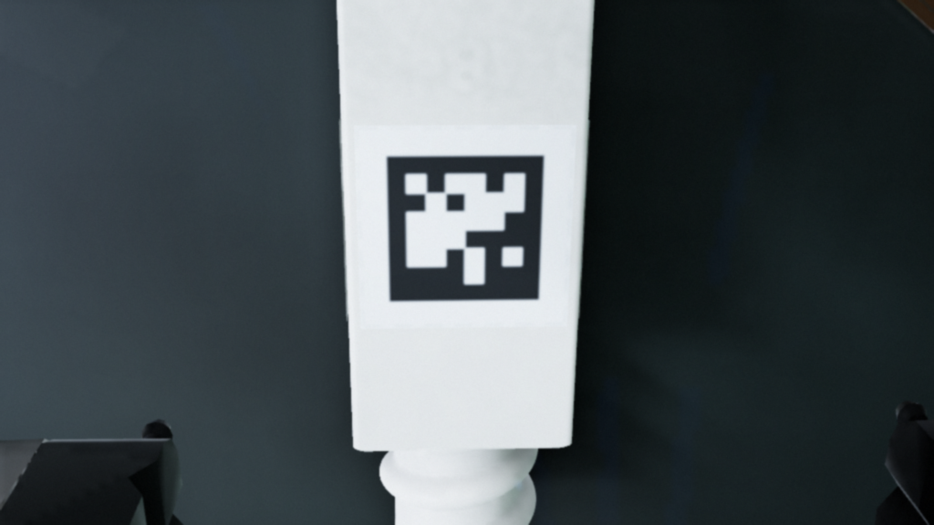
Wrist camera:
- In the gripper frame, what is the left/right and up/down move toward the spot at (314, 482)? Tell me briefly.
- Go 2.8 cm left and 4.9 cm down.
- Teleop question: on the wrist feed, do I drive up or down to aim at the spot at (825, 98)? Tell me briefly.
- Up, in the image.
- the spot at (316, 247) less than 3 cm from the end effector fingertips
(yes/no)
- No
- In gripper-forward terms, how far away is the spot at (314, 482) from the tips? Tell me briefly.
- Roughly 7.6 cm ahead of the tips.
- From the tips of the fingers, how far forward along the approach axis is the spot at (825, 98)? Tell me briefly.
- 7.6 cm ahead.
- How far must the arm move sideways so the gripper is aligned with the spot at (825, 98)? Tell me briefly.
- For the spot at (825, 98): 5.2 cm right.
